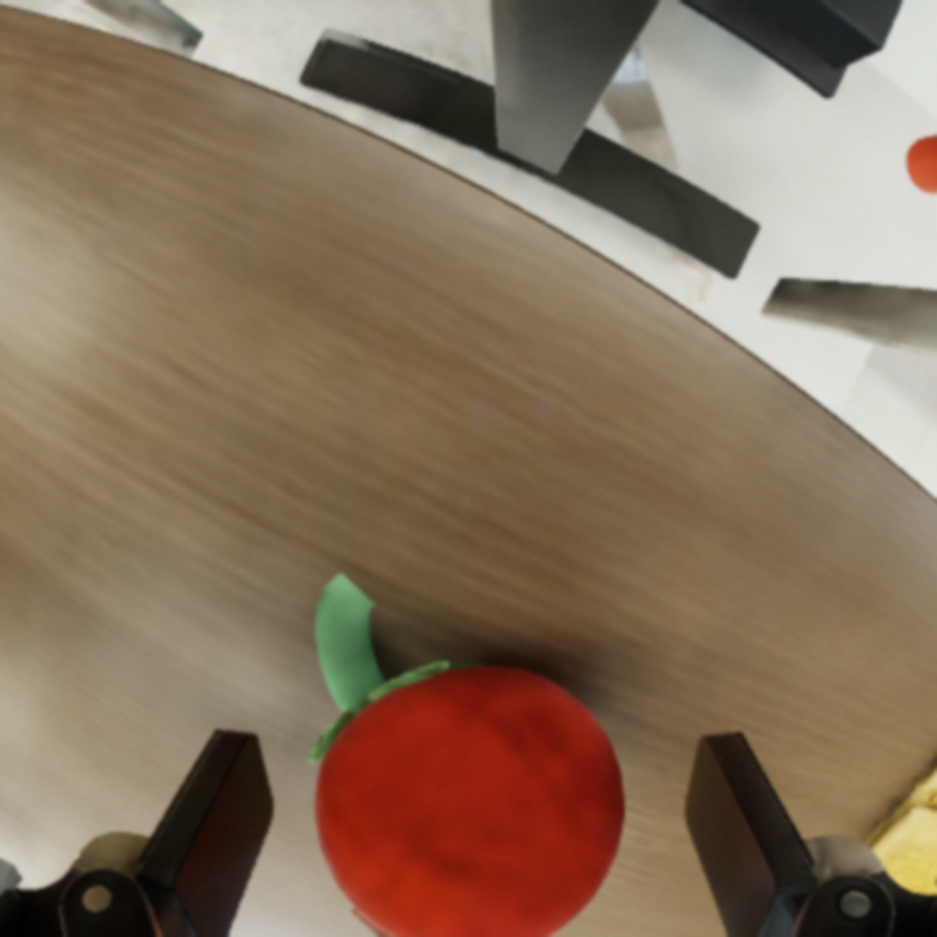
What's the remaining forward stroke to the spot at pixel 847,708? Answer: about 7 mm
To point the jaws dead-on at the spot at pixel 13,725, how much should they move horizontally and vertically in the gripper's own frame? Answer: left 132 mm / down 24 mm
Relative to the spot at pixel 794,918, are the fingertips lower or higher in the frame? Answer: higher
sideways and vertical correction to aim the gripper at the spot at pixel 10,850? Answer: left 182 mm / down 103 mm
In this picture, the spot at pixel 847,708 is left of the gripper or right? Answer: right
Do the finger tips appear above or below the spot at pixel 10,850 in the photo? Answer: above
